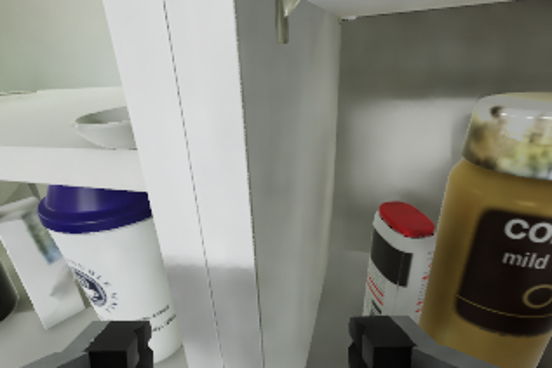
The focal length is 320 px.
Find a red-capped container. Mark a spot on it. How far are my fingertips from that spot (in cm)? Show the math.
Where the fingertips would meet: pixel (250, 341), depth: about 9.0 cm
Red-capped container: pixel (394, 286), depth: about 21.9 cm
Ahead = object depth - fingertip depth = 21.9 - 9.0 = 12.9 cm
Right of the fingertips: about 9.9 cm
Down from the fingertips: about 1.6 cm
Total distance = sqrt(ahead^2 + right^2 + down^2) = sqrt(12.9^2 + 9.9^2 + 1.6^2) = 16.3 cm
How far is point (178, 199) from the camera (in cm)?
10.0
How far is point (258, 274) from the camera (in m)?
0.11
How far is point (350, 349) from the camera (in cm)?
8.8
